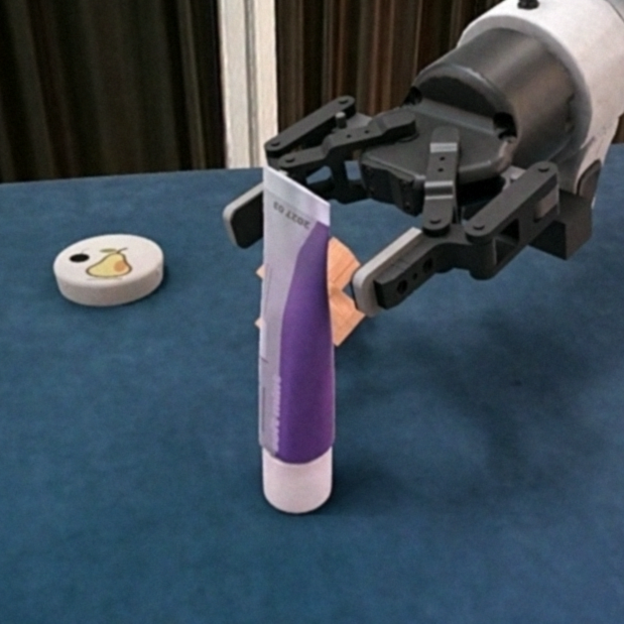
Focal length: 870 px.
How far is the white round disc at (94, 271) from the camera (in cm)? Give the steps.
Physical span ≈ 6.9 cm
Opposite edges: (56, 277), (163, 262)
Span in pixels = √((163 − 56)² + (277 − 262)²) = 108 px
Depth = focal length × physical span ÷ span in pixels = 870 × 6.9 ÷ 108 = 55.6 cm
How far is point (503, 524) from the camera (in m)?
0.41
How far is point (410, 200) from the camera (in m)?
0.40
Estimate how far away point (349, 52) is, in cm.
96.1
